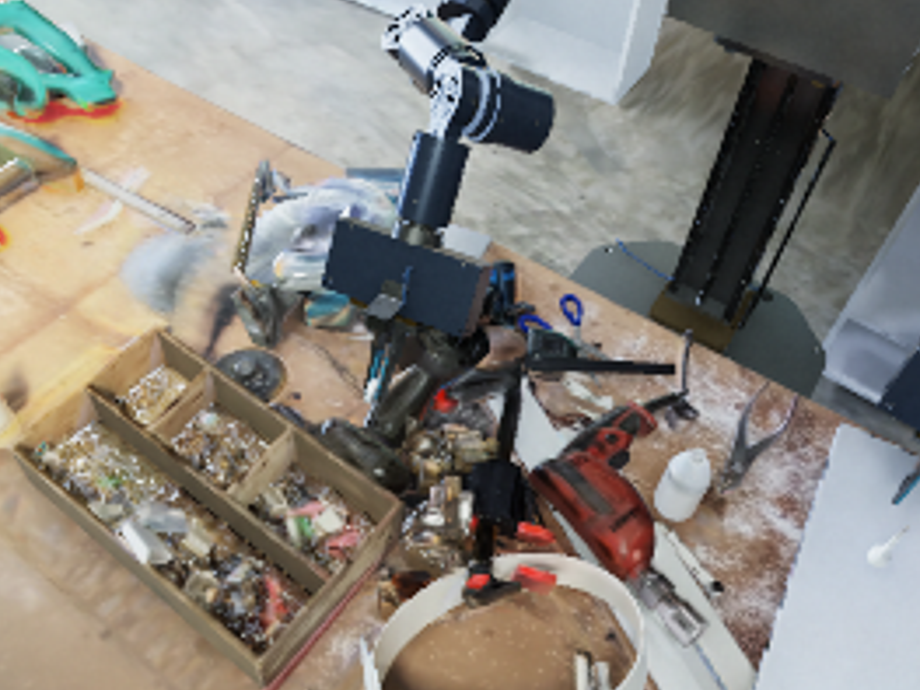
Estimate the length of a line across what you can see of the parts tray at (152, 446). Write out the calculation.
Physical size ~ 22.1 cm
Opposite edges: (133, 574), (278, 410)
Size in pixels = sqrt((278 - 133)**2 + (574 - 410)**2) = 219 px
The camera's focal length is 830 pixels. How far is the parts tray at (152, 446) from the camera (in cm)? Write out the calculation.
Depth = focal length * physical size / size in pixels = 830 * 22.1 / 219 = 83.8 cm
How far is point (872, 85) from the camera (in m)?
0.973
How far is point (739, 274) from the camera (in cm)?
160.6
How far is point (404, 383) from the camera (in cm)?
97.6
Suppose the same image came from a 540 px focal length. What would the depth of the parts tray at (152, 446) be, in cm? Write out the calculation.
Depth = focal length * physical size / size in pixels = 540 * 22.1 / 219 = 54.5 cm
